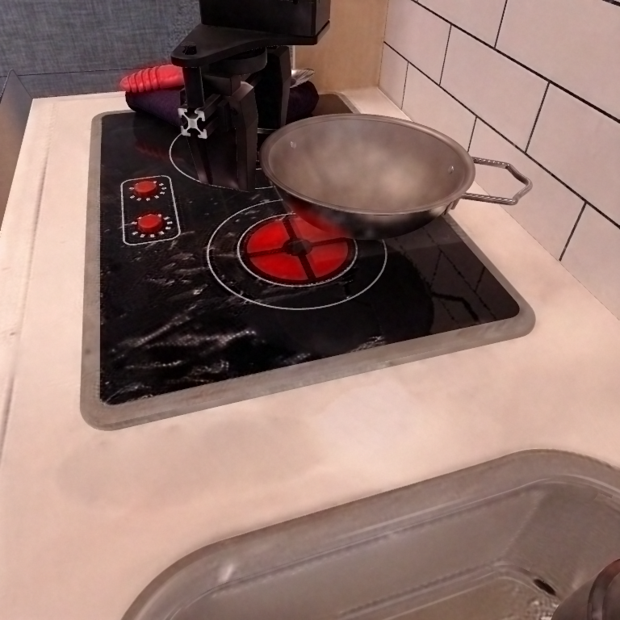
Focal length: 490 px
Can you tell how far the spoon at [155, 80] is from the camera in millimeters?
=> 338 millimeters
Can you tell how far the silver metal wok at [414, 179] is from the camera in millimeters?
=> 257 millimeters
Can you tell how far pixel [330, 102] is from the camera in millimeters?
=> 387 millimeters
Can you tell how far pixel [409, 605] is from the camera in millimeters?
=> 194 millimeters
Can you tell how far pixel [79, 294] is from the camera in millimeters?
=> 231 millimeters
